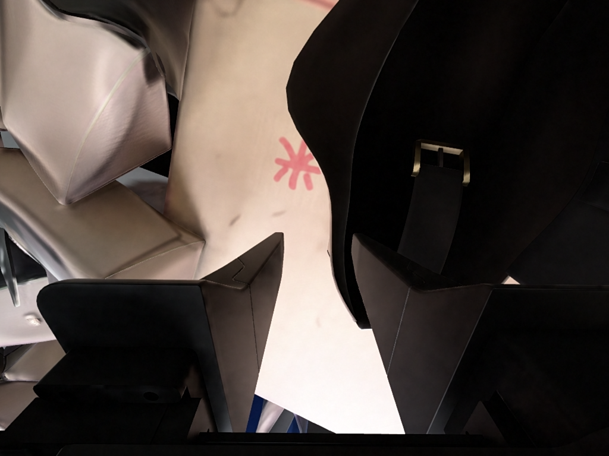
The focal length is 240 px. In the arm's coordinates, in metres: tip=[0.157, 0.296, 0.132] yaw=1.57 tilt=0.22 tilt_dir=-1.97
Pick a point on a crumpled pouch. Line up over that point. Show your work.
Crumpled pouch: at (6, 252)
Where the gripper would land: (339, 185)
Gap right in the image: about -0.388 m
Gap up in the image: about -0.087 m
Image right, in the arm's axes = (cos(yaw), sin(yaw)) = (cos(1.57), sin(1.57)) = (0.001, 1.000)
Image up, in the arm's axes = (-sin(yaw), cos(yaw)) = (-1.000, 0.001)
Move = gap right * image right + gap up * image up = -0.388 * (0.001, 1.000) + (-0.087) * (-1.000, 0.001) = (0.087, -0.388) m
New position = tip + move = (0.157, 0.296) + (0.087, -0.388) = (0.244, -0.092) m
Distance to move = sqrt(0.087^2 + (-0.388)^2) = 0.398 m
Lined up already (within 0.02 m)? 0.398 >= 0.02, so no
